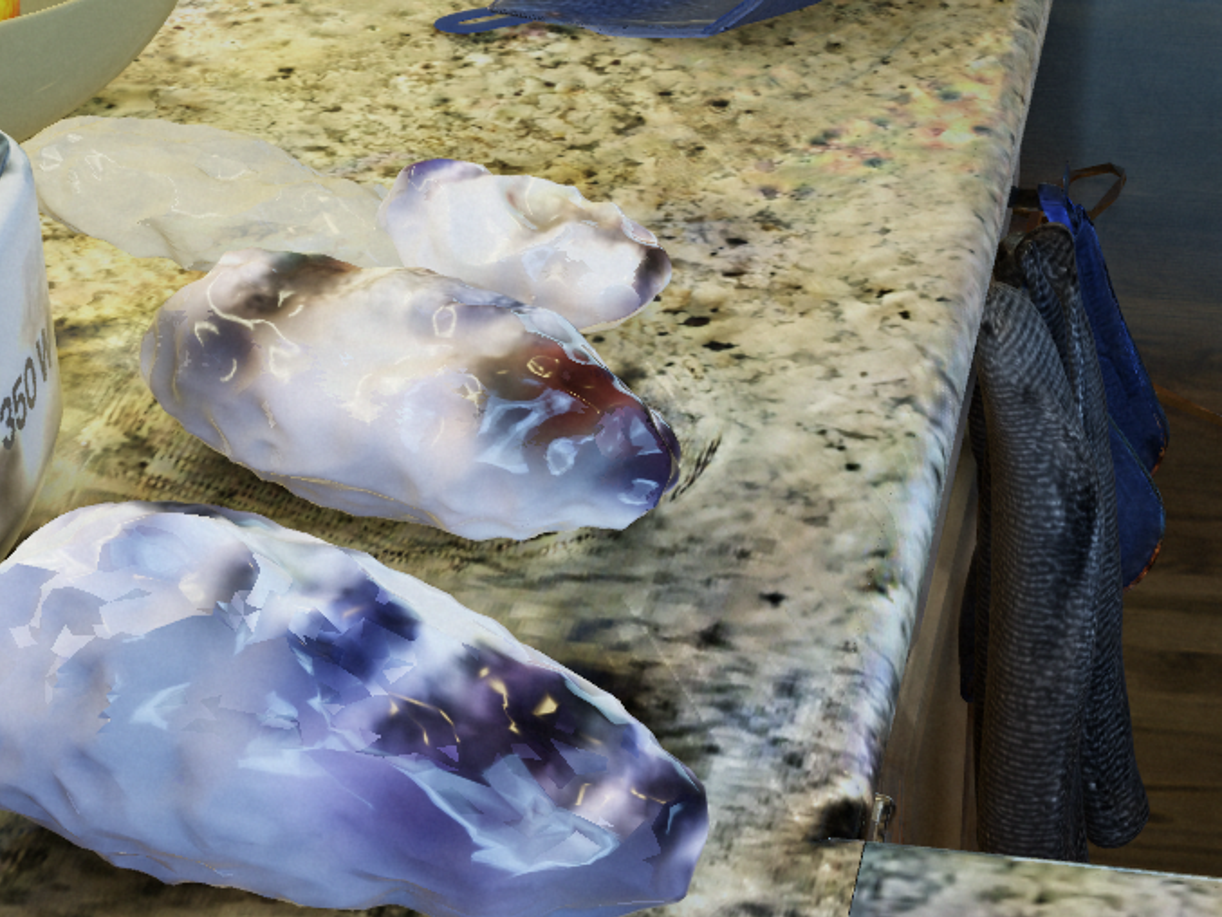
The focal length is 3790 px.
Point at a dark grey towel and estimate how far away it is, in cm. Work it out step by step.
Pixel: (1092, 786)
Edge pixels: (978, 547), (1118, 541)
Size in the image = √((1118 − 978)² + (547 − 541)²) = 140 px
True size ≈ 6.7 cm
Distance = focal length × true size / size in the image = 3790 × 6.7 / 140 = 181.4 cm
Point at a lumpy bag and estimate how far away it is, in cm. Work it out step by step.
Pixel: (358, 706)
Edge pixels: (249, 891), (369, 554)
Size in the image = √((369 − 249)² + (891 − 554)²) = 358 px
True size ≈ 10.8 cm
Distance = focal length × true size / size in the image = 3790 × 10.8 / 358 = 114.3 cm
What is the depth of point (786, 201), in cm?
156.3
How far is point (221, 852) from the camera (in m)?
1.119
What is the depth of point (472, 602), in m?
1.304
